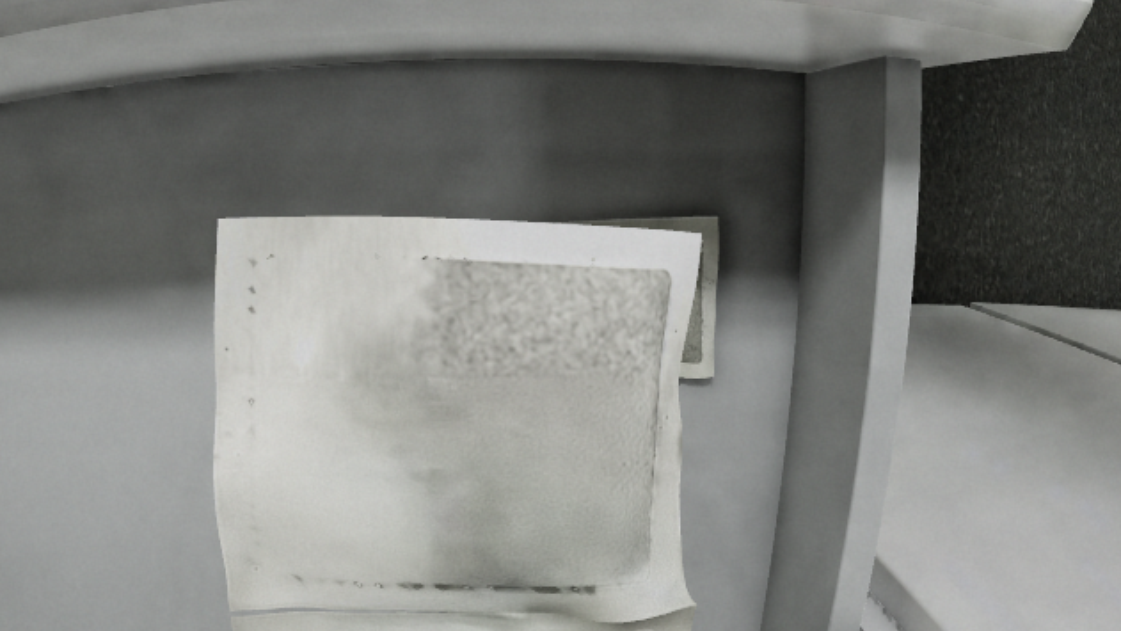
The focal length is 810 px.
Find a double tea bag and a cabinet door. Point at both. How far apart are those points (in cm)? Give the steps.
Double tea bag: pixel (427, 377), depth ~ 11.7 cm
Cabinet door: pixel (1102, 535), depth ~ 29.9 cm
Offset in the image plane ~ 30.3 cm
Depth offset = 29.9 - 11.7 = 18.2 cm
Straight-line distance = sqrt(offset in the image plane**2 + depth offset**2) = sqrt(30.3**2 + 18.2**2) = 35.3 cm
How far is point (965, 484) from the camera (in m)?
0.368
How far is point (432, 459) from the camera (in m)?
0.118
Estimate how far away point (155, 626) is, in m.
0.340
